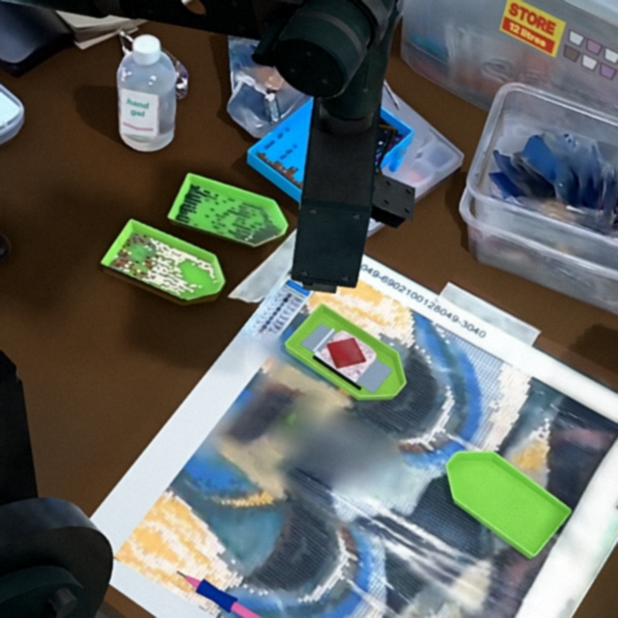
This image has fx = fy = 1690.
farther target (the small clear plastic bottle at (156, 84), point (232, 1))	small clear plastic bottle at (156, 84)
line length the clear stacked containers at (583, 286) to the small clear plastic bottle at (156, 84) (metres)	0.4
the empty green tray at (473, 472) z distance from camera (metres)	1.2
nearer the camera, the clear stacked containers at (583, 286) or point (41, 518)	point (41, 518)
